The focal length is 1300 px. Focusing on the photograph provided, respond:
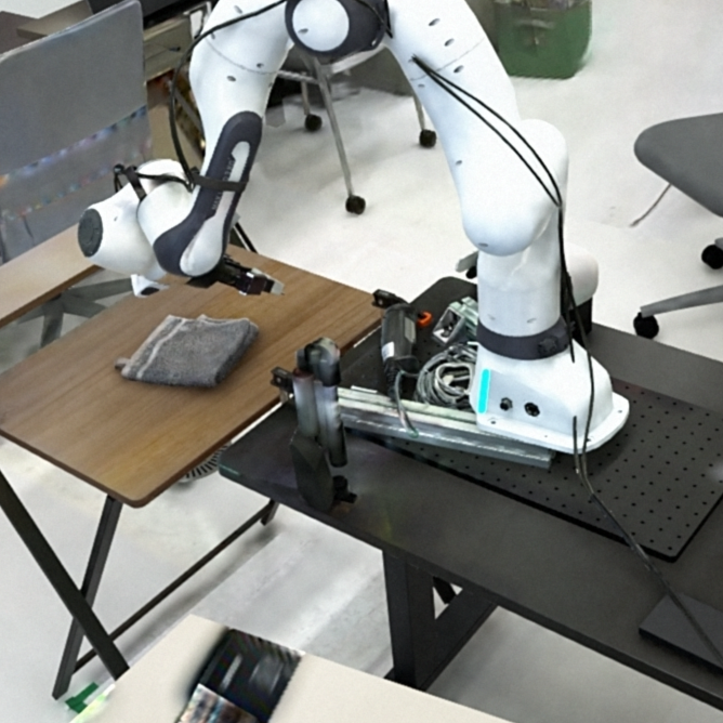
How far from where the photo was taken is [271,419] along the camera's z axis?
1.950 m

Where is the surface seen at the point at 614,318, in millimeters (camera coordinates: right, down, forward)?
(666, -113, 3433)

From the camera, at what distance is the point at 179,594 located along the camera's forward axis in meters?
2.727

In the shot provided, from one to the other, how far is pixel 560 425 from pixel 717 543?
0.250 meters

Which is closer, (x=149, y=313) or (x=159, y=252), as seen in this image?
(x=159, y=252)

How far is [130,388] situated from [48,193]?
3.280 feet

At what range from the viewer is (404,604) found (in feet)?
7.362

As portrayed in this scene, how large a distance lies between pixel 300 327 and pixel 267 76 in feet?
2.172

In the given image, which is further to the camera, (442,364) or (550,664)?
(550,664)

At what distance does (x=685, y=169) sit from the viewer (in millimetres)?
3064

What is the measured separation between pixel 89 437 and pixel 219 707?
729 millimetres

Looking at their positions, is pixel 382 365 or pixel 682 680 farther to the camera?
pixel 382 365

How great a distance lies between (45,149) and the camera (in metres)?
2.893

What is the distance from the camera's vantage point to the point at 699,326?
132.71 inches

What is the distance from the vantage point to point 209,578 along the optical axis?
9.054ft

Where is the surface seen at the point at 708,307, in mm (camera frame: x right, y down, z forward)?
(914, -142, 3437)

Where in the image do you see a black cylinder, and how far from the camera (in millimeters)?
(399,332), 2006 millimeters

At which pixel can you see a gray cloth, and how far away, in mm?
[185,363], 2137 mm

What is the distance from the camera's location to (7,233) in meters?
2.954
